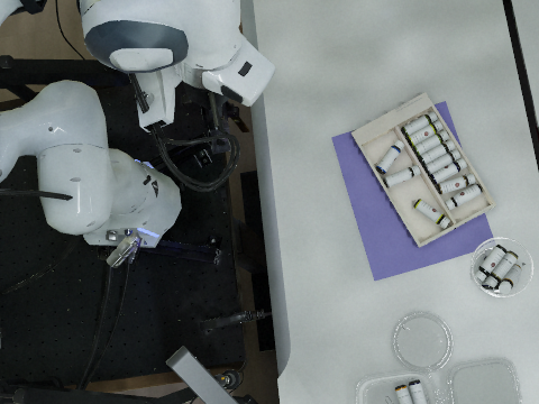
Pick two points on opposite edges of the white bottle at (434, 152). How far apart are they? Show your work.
Physical span ≈ 6.8 cm
Edge pixels: (419, 161), (447, 146)
Span in the image = √((447 - 419)² + (161 - 146)²) = 32 px
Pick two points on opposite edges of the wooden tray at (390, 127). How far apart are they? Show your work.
Physical span ≈ 28.1 cm
Edge pixels: (389, 112), (458, 226)
Span in the image = √((458 - 389)² + (226 - 112)²) = 133 px
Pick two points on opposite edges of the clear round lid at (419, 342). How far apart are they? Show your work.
Physical span ≈ 12.3 cm
Edge pixels: (391, 342), (453, 342)
Span in the image = 453 - 391 = 62 px
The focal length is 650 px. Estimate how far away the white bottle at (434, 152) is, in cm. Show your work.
Distance from the camera = focal length × physical span / span in the image = 650 × 6.8 / 32 = 138.1 cm
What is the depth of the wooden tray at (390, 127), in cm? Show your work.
Distance from the camera = focal length × physical span / span in the image = 650 × 28.1 / 133 = 137.3 cm
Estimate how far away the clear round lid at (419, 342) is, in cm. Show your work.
Distance from the camera = focal length × physical span / span in the image = 650 × 12.3 / 62 = 129.0 cm
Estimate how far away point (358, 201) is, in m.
1.385
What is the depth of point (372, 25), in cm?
147.3
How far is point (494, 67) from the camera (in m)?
1.414
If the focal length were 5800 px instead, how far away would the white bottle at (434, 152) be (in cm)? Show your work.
Distance from the camera = focal length × physical span / span in the image = 5800 × 6.8 / 32 = 1232.5 cm
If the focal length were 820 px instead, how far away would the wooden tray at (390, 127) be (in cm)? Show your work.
Distance from the camera = focal length × physical span / span in the image = 820 × 28.1 / 133 = 173.2 cm
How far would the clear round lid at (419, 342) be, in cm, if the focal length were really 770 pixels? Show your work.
Distance from the camera = focal length × physical span / span in the image = 770 × 12.3 / 62 = 152.8 cm
